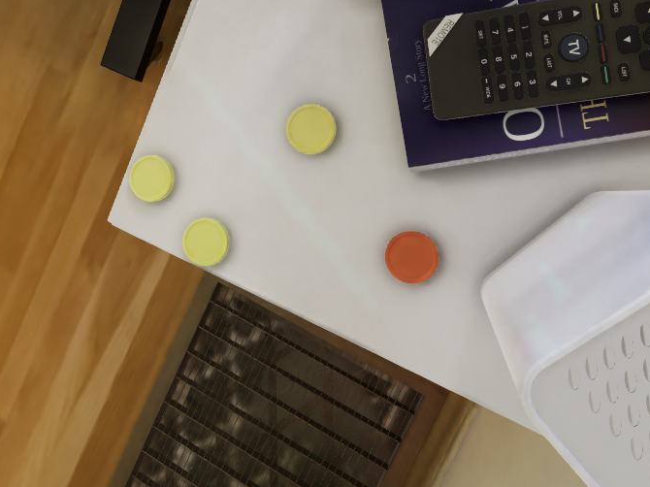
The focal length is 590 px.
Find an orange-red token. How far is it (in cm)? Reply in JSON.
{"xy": [416, 265], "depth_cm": 36.7}
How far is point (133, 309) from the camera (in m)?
1.104
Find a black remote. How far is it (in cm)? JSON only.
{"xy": [624, 37], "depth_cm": 29.6}
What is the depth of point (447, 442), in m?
0.951
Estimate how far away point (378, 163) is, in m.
0.381
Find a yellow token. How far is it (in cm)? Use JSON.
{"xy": [308, 130], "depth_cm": 38.7}
